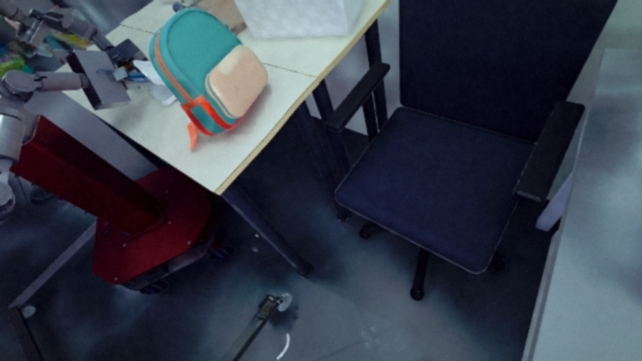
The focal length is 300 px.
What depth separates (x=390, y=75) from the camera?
4.003ft

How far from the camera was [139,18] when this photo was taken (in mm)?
1380

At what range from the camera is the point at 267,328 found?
123.8 cm

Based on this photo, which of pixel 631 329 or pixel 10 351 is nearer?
pixel 631 329

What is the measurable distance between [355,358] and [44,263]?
6.102 feet

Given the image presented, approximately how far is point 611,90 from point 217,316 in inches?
57.92

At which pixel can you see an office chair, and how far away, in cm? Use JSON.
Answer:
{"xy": [485, 62], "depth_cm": 80.9}

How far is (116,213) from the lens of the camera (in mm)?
1144

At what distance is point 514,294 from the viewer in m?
1.084

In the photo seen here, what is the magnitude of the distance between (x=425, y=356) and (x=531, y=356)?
743 mm

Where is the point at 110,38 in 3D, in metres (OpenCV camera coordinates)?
(-0.929, -0.627, 1.337)

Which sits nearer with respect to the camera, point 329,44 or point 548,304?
point 548,304

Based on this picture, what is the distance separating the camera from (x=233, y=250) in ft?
4.677

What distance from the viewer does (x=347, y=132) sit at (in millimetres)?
1714

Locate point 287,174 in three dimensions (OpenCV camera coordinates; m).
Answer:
(-0.184, -0.030, 1.657)

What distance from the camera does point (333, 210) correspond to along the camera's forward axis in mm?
1463

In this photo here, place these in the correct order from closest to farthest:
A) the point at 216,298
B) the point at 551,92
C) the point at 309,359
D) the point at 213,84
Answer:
1. the point at 213,84
2. the point at 551,92
3. the point at 309,359
4. the point at 216,298

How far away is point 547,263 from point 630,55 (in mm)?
741
